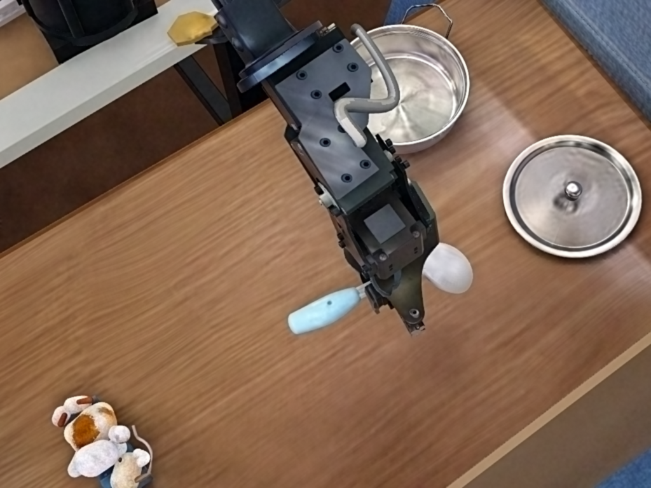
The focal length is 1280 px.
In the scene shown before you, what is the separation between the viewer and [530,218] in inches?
35.87

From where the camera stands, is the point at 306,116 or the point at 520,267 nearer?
the point at 306,116

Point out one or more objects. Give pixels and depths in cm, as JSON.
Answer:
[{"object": "white toy", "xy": [101, 427], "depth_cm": 82.4}, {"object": "silver pot lid", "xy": [587, 178], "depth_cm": 91.9}]

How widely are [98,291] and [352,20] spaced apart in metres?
0.974

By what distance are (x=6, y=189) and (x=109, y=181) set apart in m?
0.141

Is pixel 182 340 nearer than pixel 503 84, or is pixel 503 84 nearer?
pixel 182 340

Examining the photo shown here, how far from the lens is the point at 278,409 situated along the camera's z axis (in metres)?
0.870

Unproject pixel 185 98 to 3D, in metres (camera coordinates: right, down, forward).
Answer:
(-0.193, -0.201, 1.767)

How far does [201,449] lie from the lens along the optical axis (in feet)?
2.829

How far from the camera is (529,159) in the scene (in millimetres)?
931

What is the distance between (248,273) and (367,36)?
30.1cm

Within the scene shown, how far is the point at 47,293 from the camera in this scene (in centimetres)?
91.7

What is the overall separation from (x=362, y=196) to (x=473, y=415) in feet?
0.842

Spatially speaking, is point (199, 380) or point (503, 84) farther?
point (503, 84)

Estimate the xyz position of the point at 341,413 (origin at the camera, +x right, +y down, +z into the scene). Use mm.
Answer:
(11, 115, 866)

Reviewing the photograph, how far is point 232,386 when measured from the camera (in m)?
0.879

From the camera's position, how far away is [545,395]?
0.862 meters

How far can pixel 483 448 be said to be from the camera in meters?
0.850
